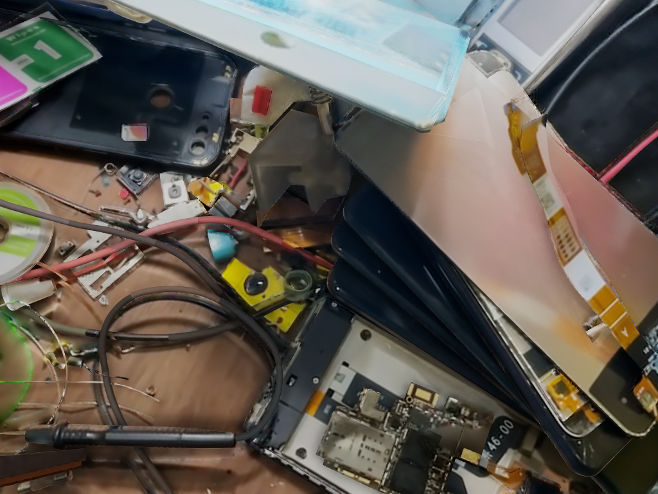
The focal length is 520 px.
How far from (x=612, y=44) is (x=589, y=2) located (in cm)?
2.1

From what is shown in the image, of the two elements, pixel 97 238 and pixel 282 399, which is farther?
pixel 97 238

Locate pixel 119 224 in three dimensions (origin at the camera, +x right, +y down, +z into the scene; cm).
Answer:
(-10.3, -1.1, 25.6)

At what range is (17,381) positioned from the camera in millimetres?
234

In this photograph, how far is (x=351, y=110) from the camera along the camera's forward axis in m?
0.246

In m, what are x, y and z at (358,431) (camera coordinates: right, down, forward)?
(0.013, 0.080, 0.227)

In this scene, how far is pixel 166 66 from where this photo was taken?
28.0 centimetres

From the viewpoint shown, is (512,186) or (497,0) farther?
(497,0)

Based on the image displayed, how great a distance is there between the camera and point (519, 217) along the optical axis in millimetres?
215

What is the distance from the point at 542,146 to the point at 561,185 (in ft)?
0.107

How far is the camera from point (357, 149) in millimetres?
212

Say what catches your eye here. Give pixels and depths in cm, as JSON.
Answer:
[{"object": "small circuit board", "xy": [383, 457], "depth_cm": 22.5}, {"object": "black phone back cover", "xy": [175, 72], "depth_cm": 28.0}, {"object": "phone display", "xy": [576, 264], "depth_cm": 19.3}]

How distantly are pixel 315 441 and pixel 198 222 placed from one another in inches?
4.55

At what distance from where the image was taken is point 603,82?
23.4cm

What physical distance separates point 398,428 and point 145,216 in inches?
6.18

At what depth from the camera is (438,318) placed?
223 millimetres

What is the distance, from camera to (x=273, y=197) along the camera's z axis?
0.232m

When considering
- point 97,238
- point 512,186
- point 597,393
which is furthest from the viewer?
point 97,238
